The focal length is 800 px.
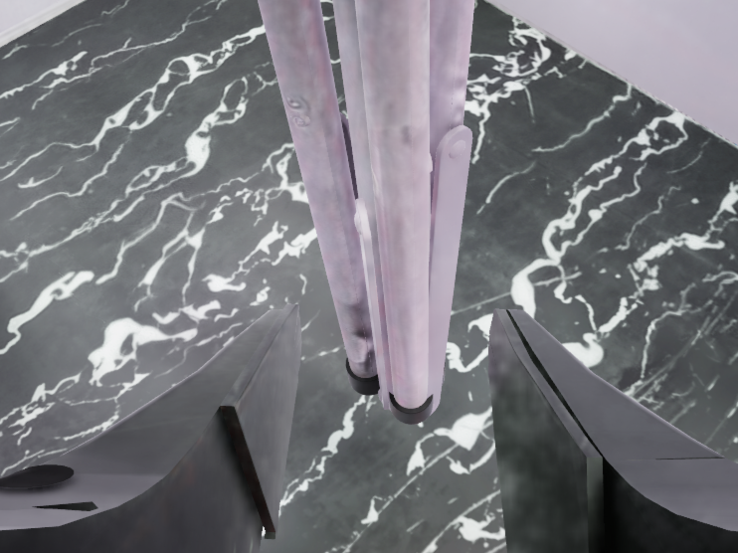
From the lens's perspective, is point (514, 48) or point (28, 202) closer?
point (28, 202)

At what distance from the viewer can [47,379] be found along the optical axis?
42.0 cm

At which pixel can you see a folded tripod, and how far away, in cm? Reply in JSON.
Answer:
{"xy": [412, 214], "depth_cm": 18.7}

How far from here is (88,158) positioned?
505mm

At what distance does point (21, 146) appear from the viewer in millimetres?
513

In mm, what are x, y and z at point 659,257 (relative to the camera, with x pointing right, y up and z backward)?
(164, 11, -451)

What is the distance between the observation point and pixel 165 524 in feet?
0.261

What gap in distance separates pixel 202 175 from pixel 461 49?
339mm

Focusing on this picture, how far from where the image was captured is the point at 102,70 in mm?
550

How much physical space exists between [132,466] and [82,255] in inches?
16.14

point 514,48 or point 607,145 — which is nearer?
point 607,145

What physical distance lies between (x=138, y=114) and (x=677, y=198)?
34.2 centimetres

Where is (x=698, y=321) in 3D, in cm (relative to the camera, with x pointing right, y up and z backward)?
(17.6, -2.4, -42.7)

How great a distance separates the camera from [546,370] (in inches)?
4.40

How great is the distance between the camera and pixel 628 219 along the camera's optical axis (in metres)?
0.466

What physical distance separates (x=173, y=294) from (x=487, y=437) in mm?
189

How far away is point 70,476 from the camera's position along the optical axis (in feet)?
0.245
